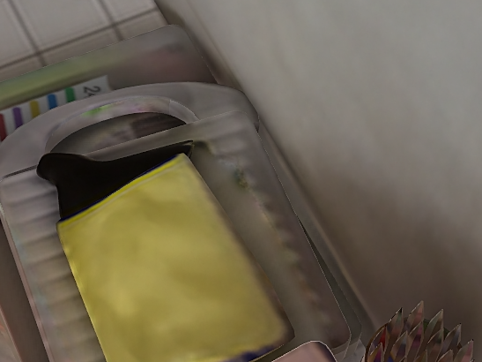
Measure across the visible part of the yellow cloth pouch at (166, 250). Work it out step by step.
Actual size ≈ 8.3 cm
Endpoints: (77, 285), (233, 224)
Size in the image = sqrt((233 - 77)^2 + (285 - 224)^2) = 168 px
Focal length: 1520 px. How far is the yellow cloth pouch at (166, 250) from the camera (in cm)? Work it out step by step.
Depth = focal length * actual size / size in the image = 1520 * 8.3 / 168 = 75.1 cm
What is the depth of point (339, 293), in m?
0.791
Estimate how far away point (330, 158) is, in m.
0.749
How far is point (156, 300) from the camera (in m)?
0.734
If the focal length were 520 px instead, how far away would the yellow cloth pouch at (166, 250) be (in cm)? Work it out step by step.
Depth = focal length * actual size / size in the image = 520 * 8.3 / 168 = 25.7 cm
